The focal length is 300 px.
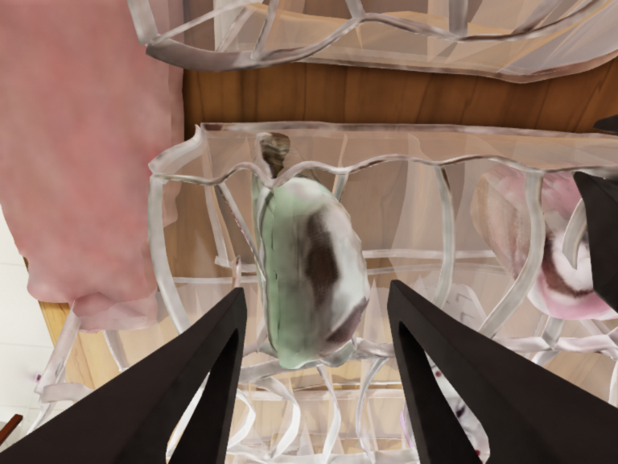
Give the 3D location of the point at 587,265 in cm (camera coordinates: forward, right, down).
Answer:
(12.2, 11.2, 1.3)

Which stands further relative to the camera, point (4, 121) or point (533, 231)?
point (4, 121)

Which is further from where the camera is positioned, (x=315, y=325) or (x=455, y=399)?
(x=455, y=399)

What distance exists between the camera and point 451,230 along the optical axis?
0.383 feet

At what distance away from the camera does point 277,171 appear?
0.114 metres

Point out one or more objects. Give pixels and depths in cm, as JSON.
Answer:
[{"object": "rolled green garment", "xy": [322, 296], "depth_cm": 11.2}]

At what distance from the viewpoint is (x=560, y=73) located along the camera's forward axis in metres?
0.163

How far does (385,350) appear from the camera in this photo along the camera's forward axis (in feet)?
0.481

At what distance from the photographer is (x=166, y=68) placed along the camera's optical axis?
150 mm

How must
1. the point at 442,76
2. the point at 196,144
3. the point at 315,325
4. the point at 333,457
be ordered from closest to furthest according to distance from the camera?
1. the point at 315,325
2. the point at 196,144
3. the point at 442,76
4. the point at 333,457

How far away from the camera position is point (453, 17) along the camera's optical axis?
0.301ft

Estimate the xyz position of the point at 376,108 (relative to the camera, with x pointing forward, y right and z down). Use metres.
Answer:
(0.170, 0.038, -0.069)

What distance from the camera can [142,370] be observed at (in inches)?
2.48

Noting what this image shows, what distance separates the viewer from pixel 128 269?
0.196 metres

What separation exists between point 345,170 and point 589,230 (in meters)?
0.078

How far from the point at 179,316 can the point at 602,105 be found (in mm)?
250

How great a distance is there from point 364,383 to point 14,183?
0.726 feet

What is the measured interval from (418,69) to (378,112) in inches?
1.10
